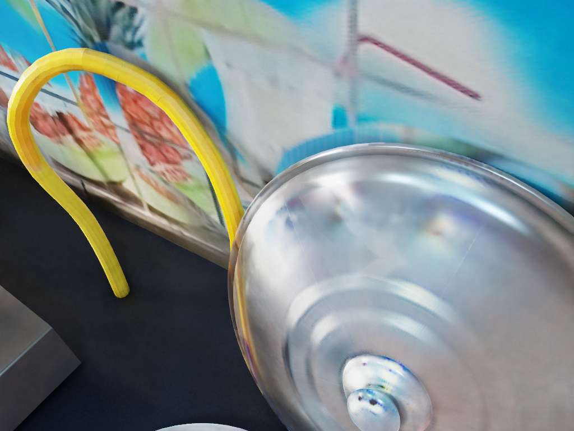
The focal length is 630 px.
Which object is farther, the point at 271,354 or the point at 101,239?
the point at 101,239

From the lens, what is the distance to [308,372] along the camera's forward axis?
1.549 feet

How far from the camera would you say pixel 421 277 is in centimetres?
38.8

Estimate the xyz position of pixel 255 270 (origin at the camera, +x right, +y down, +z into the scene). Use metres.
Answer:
(-0.024, 0.043, 0.486)

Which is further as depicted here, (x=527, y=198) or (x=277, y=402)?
(x=277, y=402)

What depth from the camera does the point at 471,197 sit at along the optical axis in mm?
370

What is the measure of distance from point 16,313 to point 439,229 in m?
0.394

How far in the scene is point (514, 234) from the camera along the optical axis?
1.186ft

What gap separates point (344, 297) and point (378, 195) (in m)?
0.074

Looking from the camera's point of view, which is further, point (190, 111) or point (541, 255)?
point (190, 111)

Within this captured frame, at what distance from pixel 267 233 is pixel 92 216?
9.20 inches

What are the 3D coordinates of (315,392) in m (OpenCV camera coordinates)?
(0.022, 0.135, 0.477)

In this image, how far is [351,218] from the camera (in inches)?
16.20

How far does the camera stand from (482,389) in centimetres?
39.0

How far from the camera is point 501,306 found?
0.370 m

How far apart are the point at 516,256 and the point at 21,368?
426mm

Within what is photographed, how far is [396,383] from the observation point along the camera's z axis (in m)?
0.410
